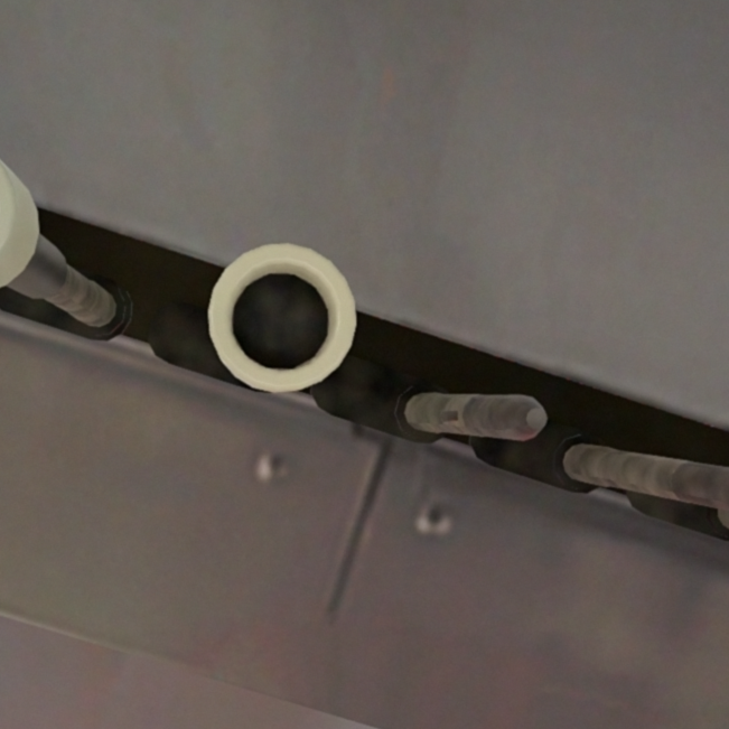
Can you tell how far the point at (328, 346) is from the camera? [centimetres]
About 18.1 centimeters

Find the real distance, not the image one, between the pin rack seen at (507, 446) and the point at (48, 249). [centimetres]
About 18.1 centimeters

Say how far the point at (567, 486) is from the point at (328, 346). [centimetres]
About 21.5 centimeters

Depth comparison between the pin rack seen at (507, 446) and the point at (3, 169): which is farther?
The pin rack seen at (507, 446)

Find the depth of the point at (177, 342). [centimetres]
About 37.1 centimeters

